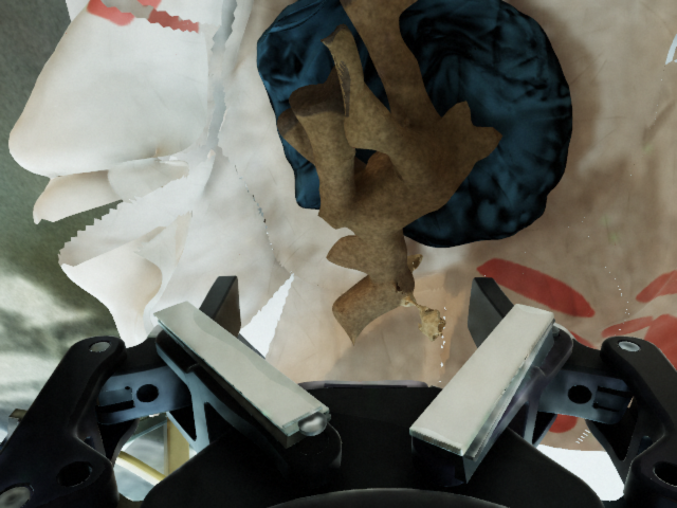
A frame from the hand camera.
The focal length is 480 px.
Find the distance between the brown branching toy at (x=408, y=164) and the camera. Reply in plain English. It's roughly 27.9 cm from the lens.
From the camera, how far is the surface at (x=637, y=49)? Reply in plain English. That's 28.5 cm.
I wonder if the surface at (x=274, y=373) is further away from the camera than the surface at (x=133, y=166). No.
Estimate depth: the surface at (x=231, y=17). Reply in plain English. Roughly 33.7 cm.
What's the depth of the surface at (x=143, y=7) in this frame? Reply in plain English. 27.7 cm.
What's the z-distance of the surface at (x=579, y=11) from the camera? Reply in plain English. Maybe 28.3 cm.
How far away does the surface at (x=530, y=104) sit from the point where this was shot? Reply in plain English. 28.8 cm, roughly.
